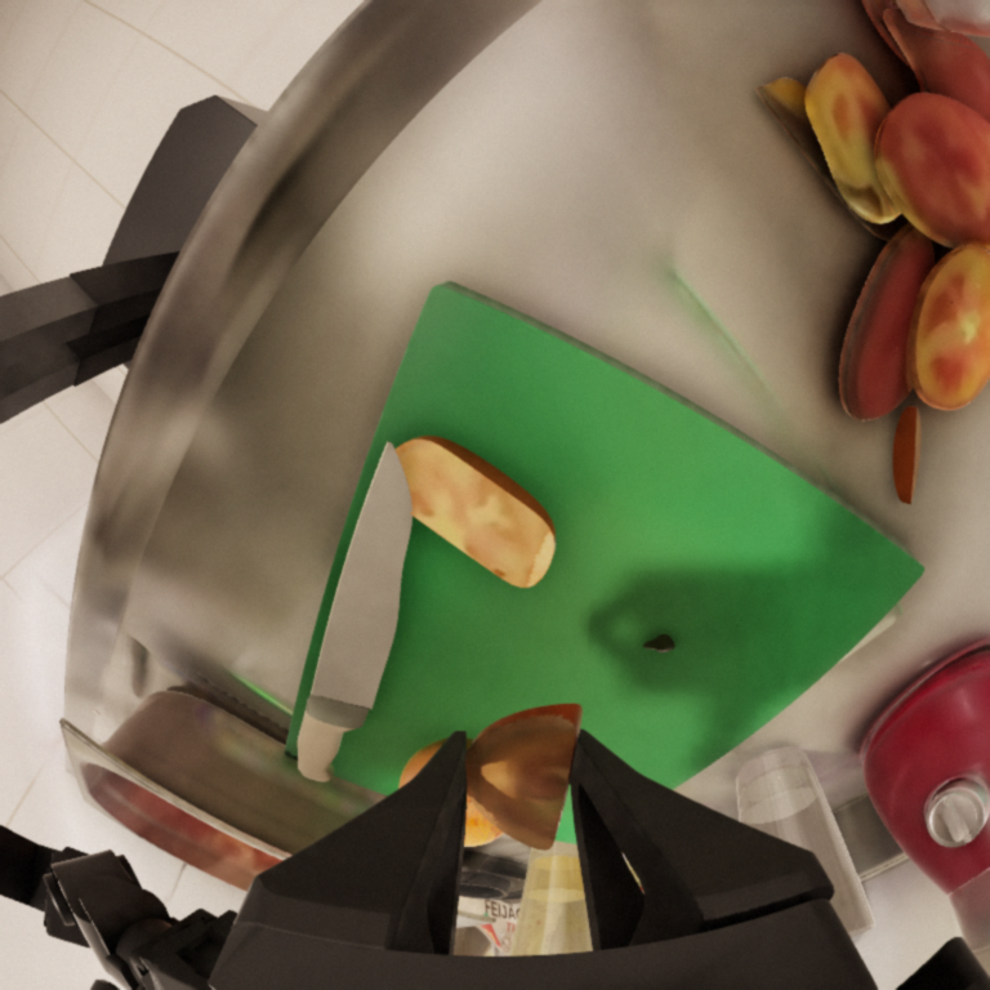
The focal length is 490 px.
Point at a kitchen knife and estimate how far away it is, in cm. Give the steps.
Position in the image: (377, 591)
Edges: (332, 605), (396, 622)
Apparent span = sqrt((396 - 332)**2 + (622 - 605)**2) = 66 px
Actual span ~ 2.7 cm
Distance = focal length * actual span / apparent span = 490 * 2.7 / 66 = 20.0 cm
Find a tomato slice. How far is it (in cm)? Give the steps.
Position in the image: (525, 531)
Edges: (449, 541), (499, 470)
Apparent span = sqrt((499 - 449)**2 + (541 - 470)**2) = 87 px
Actual span ~ 2.9 cm
Distance = focal length * actual span / apparent span = 490 * 2.9 / 87 = 16.3 cm
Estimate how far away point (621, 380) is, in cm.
14.7
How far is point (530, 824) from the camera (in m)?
0.110
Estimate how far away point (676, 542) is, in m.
0.174
